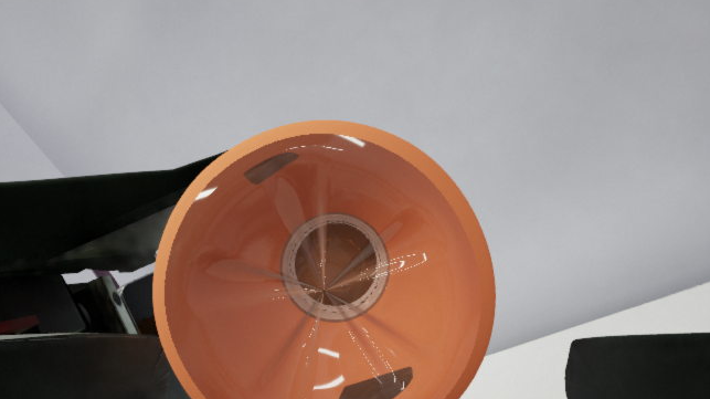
The camera depth at the orange bottle seen at (x=261, y=312) is 4.0 in.
Comparing the spot at pixel (x=521, y=159) and the spot at pixel (x=676, y=9), the smaller distance from the camera belongs to the spot at pixel (x=676, y=9).
Comparing the spot at pixel (x=583, y=142) with the spot at pixel (x=89, y=111), the nearer to the camera is the spot at pixel (x=583, y=142).
In camera coordinates, the spot at pixel (x=552, y=129) has a depth of 20.4 in.
In the real scene, the spot at pixel (x=583, y=142) and the orange bottle seen at (x=261, y=312) are separated by 18.6 in, point to point.
From the viewpoint of this photo, the spot at pixel (x=80, y=327) is 6.8 in away.
The z-distance from the camera to the spot at pixel (x=670, y=273) is 21.3 in.
